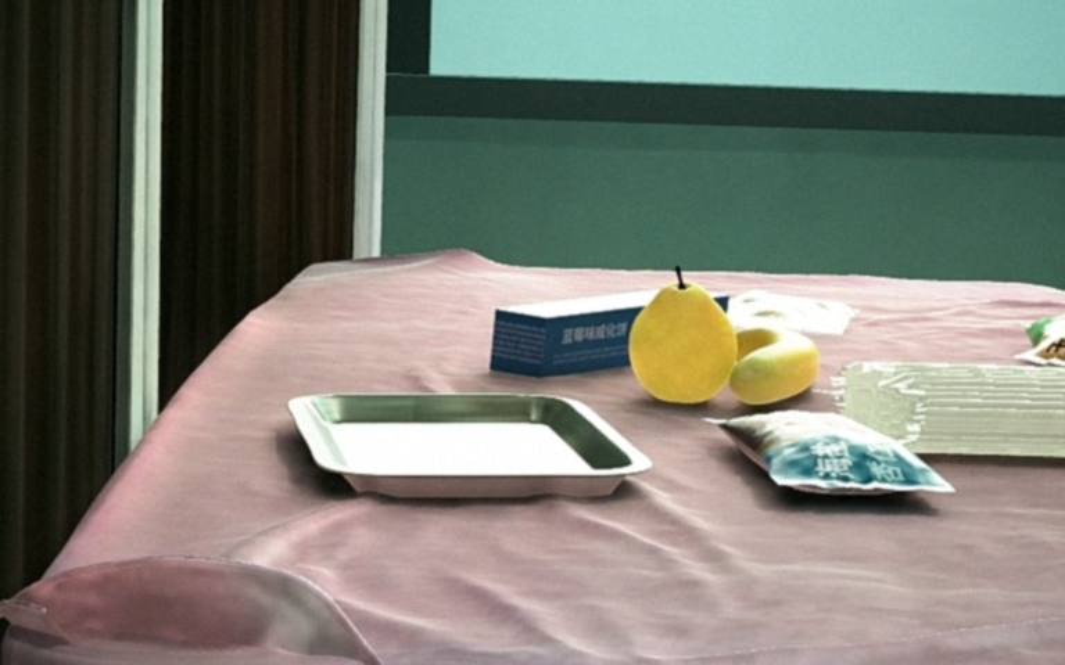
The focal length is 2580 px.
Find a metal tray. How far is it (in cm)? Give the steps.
Location: (334, 430)
Opposite edges: (307, 445), (631, 445)
Span in pixels = 631 - 307 = 324 px
True span ≈ 18.6 cm
Depth = focal length × true span / span in pixels = 2580 × 18.6 / 324 = 148.1 cm
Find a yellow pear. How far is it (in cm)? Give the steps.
Location: (676, 333)
Opposite edges: (649, 392), (717, 303)
Span in pixels = √((717 - 649)² + (392 - 303)²) = 112 px
True span ≈ 7.6 cm
Depth = focal length × true span / span in pixels = 2580 × 7.6 / 112 = 175.1 cm
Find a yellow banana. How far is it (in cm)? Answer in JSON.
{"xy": [791, 356], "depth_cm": 175.6}
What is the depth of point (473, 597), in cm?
118.8
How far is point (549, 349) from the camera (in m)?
1.818
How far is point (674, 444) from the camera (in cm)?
159.6
